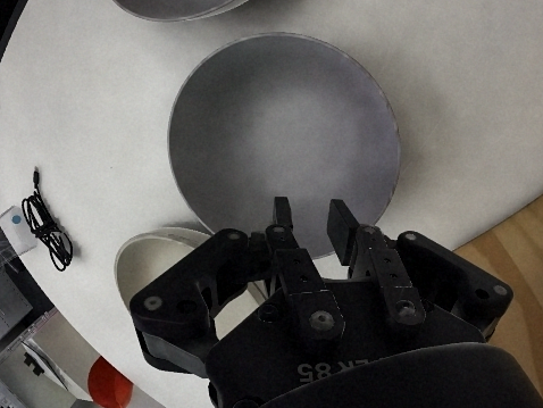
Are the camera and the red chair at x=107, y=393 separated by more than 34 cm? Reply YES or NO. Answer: YES
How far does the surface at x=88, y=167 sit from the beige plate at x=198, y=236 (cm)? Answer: 19 cm
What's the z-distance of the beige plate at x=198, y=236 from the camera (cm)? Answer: 29 cm
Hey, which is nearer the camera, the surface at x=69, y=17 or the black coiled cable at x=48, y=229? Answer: the surface at x=69, y=17
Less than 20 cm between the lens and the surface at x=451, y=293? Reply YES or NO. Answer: YES
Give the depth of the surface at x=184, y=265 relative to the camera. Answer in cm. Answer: 10 cm
